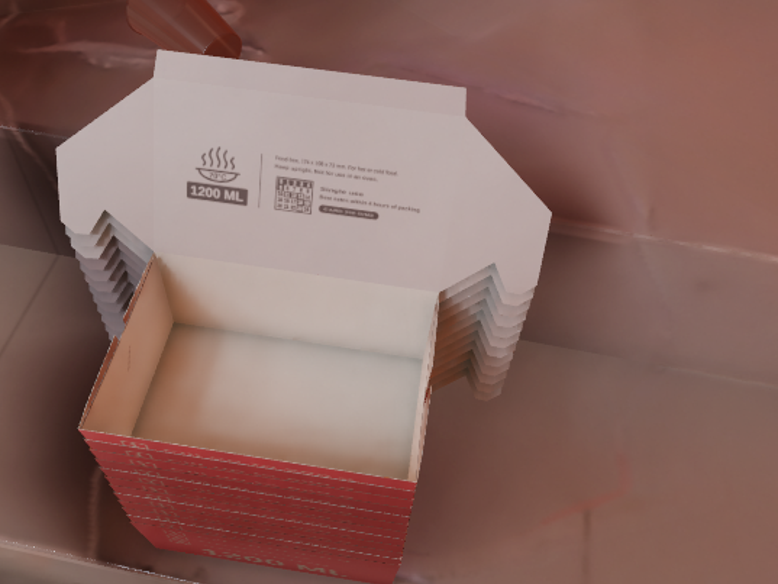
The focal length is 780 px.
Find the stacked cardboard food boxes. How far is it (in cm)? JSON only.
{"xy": [189, 476], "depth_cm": 43.0}
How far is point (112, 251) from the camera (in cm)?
49.7
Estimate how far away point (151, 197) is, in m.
0.465
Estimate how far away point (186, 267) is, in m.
0.485
